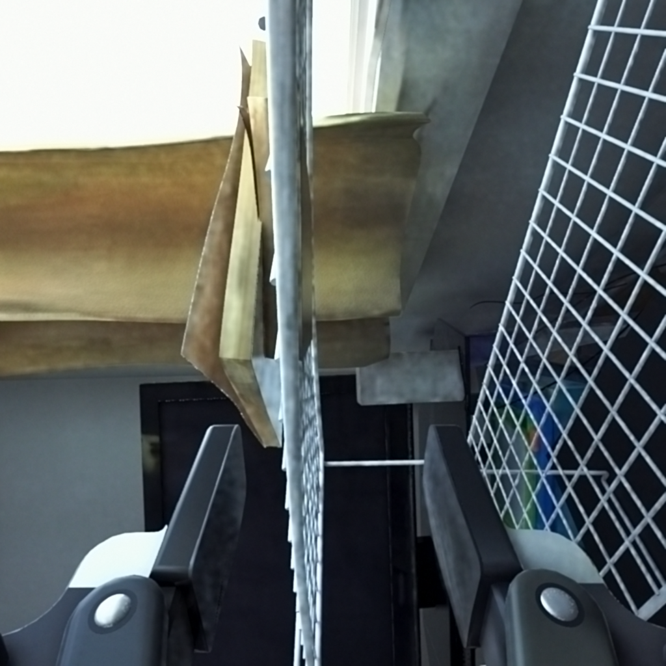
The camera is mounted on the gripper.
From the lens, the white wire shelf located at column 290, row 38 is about 8 centimeters away.
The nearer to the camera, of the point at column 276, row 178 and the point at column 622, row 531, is the point at column 276, row 178.
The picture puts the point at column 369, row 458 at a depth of 101 centimeters.
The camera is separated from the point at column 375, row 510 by 102 centimeters.
